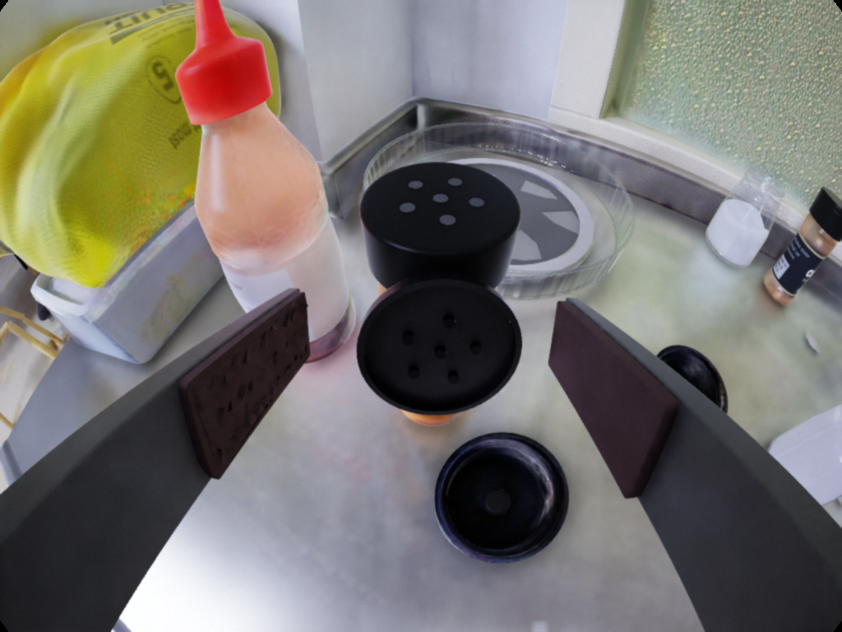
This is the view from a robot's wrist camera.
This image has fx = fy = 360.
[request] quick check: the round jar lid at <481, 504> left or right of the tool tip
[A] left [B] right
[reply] [B] right
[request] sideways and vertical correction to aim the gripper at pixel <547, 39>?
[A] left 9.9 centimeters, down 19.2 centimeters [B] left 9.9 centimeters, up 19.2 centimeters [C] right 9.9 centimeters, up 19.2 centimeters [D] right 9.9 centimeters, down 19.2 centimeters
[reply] [C] right 9.9 centimeters, up 19.2 centimeters
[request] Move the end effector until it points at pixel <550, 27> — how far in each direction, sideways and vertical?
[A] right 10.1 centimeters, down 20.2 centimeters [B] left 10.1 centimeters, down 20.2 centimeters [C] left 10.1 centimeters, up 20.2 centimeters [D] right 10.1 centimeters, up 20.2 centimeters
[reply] [D] right 10.1 centimeters, up 20.2 centimeters
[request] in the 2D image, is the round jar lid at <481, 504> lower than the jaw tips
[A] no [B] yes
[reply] [B] yes
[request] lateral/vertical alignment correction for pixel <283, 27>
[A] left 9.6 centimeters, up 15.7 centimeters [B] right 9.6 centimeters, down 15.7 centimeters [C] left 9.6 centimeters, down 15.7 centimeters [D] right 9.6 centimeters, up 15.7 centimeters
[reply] [A] left 9.6 centimeters, up 15.7 centimeters
